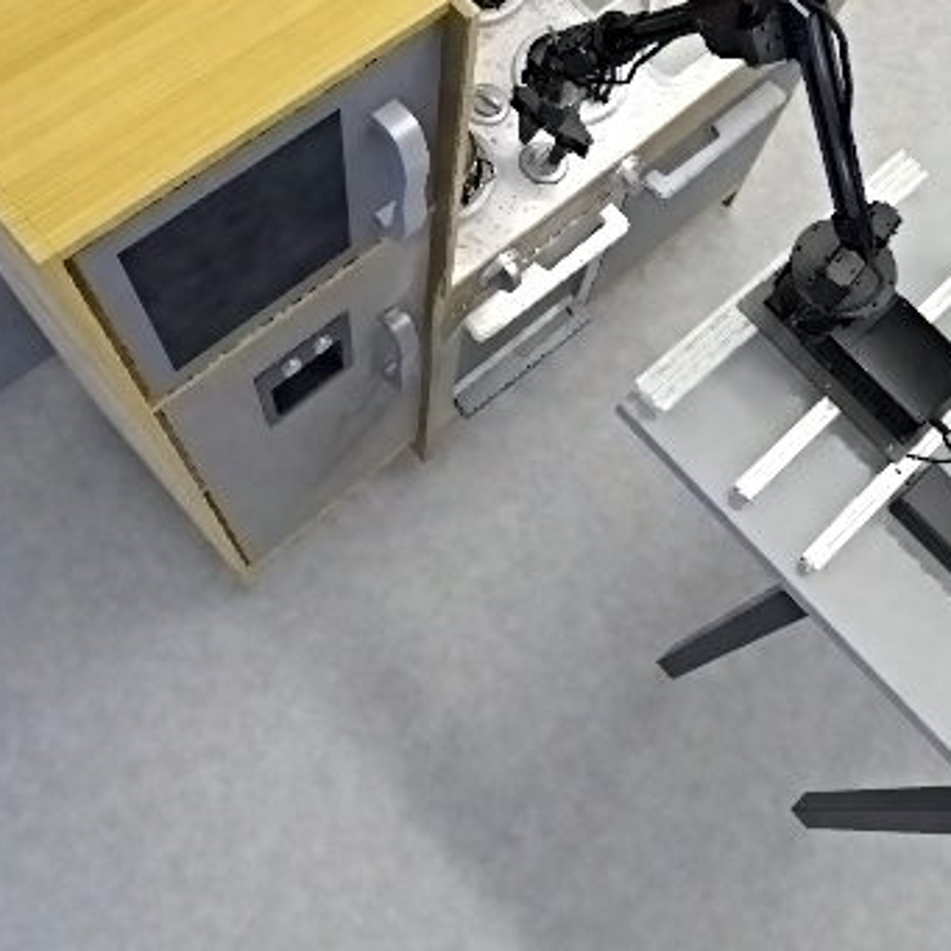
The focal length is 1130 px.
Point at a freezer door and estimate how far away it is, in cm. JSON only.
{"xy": [177, 249], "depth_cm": 74.5}
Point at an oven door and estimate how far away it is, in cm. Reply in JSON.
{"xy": [481, 361], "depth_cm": 156.6}
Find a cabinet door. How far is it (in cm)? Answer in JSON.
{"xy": [701, 165], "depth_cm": 142.8}
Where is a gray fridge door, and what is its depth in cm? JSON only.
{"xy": [235, 430], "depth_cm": 107.7}
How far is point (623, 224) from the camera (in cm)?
137.9
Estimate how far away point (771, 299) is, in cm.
108.4
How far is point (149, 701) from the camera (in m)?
1.533
